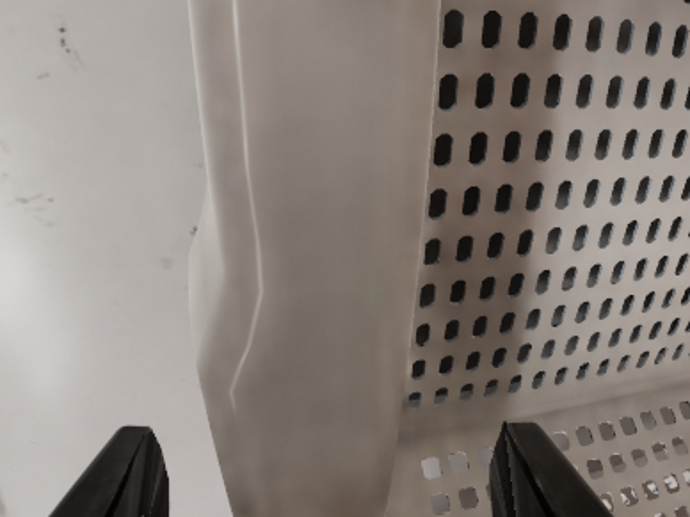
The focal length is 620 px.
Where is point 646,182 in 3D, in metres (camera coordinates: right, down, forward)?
(0.096, -0.025, 0.179)

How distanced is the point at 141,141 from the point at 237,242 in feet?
0.380

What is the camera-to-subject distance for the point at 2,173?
138 millimetres

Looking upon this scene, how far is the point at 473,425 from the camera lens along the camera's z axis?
8.52 inches

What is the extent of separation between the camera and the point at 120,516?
7.4 cm

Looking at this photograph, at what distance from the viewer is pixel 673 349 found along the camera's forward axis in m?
0.221

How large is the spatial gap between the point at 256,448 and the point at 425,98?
3.1 centimetres

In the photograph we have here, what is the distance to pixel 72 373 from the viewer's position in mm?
181

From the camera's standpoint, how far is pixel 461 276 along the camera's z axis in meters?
0.176

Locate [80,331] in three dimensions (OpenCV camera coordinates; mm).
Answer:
(-79, 21, 172)

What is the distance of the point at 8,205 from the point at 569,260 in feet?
0.529

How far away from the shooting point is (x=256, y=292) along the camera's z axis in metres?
0.040

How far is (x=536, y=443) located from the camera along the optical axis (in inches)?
3.46
